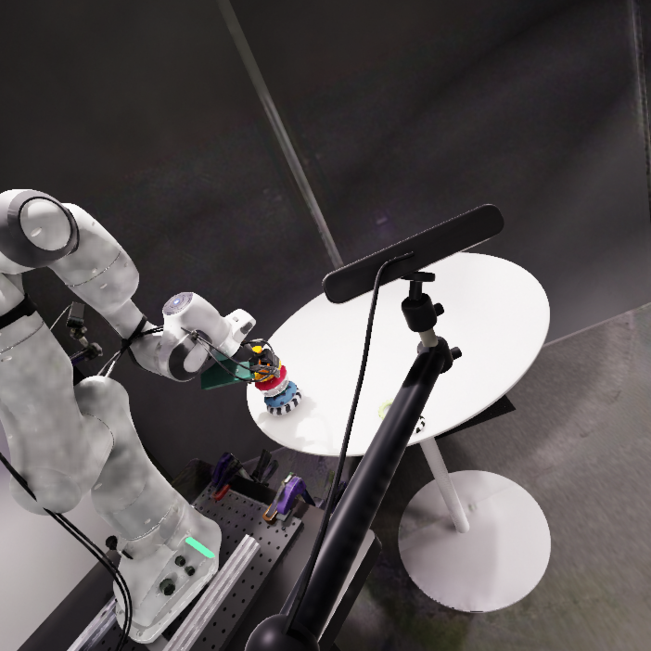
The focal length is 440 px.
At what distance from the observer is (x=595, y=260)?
7.538 ft

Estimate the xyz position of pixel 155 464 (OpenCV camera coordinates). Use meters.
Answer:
(-1.000, 0.813, 2.606)

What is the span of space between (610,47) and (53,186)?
7.935ft

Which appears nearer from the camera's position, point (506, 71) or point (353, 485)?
point (353, 485)

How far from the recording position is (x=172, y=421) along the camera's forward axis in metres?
2.51

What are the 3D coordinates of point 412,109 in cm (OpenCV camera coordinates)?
(36.9, -91.9, 187.3)

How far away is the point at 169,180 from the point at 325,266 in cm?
80.3

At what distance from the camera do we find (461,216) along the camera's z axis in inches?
15.67

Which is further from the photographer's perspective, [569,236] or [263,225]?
[569,236]

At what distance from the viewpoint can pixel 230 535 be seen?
0.90 meters

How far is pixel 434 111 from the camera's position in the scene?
6.185 ft

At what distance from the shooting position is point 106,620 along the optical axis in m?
0.83

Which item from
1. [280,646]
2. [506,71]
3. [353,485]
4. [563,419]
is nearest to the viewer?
[280,646]

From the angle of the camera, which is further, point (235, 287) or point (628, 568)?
point (235, 287)

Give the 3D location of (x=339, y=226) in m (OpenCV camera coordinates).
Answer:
(0.068, -0.467, 2.082)

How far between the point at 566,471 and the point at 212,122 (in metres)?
2.08

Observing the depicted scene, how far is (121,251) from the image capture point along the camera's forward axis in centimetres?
75.8

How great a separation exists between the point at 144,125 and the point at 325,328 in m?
1.16

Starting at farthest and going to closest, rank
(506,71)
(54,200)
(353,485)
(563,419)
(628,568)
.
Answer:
(563,419), (506,71), (628,568), (54,200), (353,485)

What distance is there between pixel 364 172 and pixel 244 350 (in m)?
1.25

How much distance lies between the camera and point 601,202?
7.062 ft

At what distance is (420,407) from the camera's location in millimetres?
387

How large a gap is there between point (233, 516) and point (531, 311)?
2.845 feet
